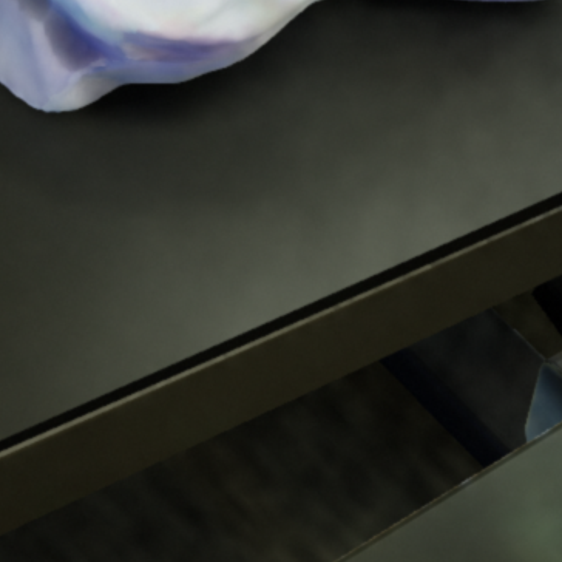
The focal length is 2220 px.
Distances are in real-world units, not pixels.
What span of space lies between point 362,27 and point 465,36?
3.0 cm

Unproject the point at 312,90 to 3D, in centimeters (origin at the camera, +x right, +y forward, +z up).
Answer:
(0.8, 58.1, 5.0)

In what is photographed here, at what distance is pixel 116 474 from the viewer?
0.510 metres

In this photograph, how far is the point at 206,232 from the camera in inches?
21.04

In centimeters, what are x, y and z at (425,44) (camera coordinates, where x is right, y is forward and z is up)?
(3.9, 60.5, 6.5)

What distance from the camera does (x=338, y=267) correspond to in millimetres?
535

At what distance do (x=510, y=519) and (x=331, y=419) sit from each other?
4.016 ft

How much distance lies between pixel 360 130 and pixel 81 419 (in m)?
0.129

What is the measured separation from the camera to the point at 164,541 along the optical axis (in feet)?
4.588

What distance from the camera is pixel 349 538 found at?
1.431 meters

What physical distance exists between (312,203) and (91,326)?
74 millimetres

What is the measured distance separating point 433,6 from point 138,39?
0.115m

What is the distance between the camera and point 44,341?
1.636 feet

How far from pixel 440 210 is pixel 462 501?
283mm

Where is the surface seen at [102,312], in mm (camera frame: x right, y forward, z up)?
(-41, 509, -7)

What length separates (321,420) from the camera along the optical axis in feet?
4.912

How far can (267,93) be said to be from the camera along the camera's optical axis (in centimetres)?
57.6

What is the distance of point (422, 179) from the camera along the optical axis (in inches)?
22.22
